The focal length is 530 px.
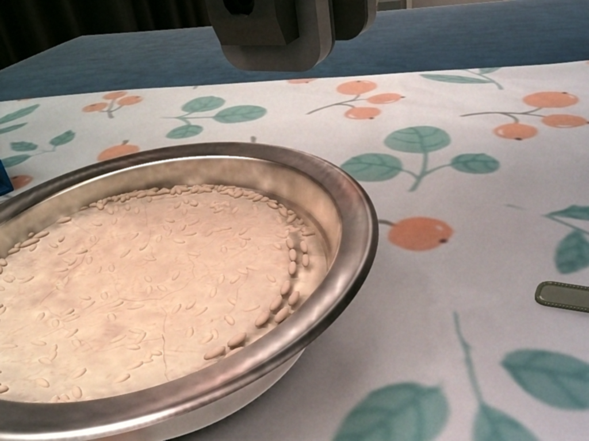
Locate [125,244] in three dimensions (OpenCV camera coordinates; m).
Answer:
(-0.057, 0.008, 0.179)

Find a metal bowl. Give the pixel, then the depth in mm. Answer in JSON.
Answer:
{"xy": [152, 418], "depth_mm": 98}

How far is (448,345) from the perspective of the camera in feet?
0.512

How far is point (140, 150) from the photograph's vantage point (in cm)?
31.5

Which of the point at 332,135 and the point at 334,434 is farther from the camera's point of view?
the point at 332,135

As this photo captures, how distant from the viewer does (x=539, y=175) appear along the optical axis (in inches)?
9.19

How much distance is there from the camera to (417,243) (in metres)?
0.202

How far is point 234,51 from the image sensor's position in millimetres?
105

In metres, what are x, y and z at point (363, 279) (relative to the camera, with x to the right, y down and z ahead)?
(0.016, 0.014, 0.126)

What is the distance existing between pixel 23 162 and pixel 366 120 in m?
0.209

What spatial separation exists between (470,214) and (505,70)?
0.188 m

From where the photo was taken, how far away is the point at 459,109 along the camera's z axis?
1.012 feet

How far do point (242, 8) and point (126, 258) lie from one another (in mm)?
104

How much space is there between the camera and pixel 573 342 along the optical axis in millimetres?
151

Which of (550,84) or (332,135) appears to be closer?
(332,135)

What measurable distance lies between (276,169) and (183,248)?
0.044 m

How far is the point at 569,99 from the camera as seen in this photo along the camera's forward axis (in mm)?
302

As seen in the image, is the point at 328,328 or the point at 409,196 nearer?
the point at 328,328
